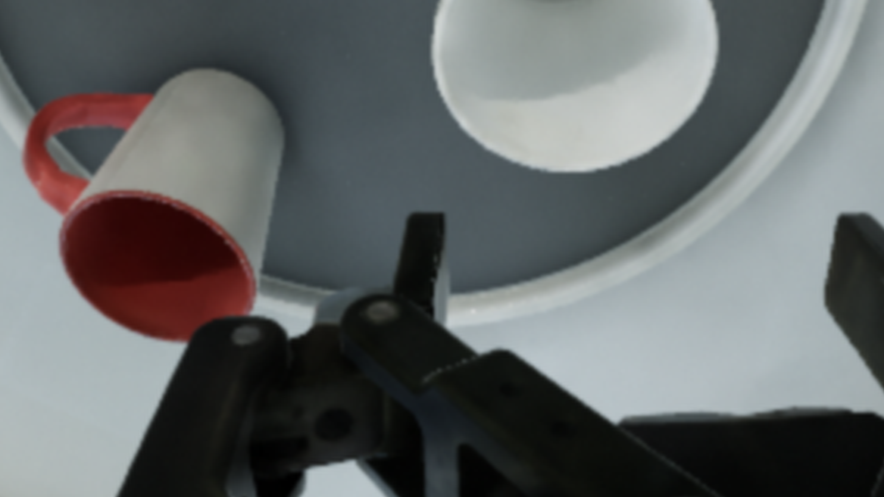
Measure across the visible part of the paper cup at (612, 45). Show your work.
Actual span ~ 8.8 cm
Endpoints: (434, 45), (717, 45)
Span in the image = 717 - 434 = 283 px
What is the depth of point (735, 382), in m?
0.59
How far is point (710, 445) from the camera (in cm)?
9.3
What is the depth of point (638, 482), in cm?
7.8
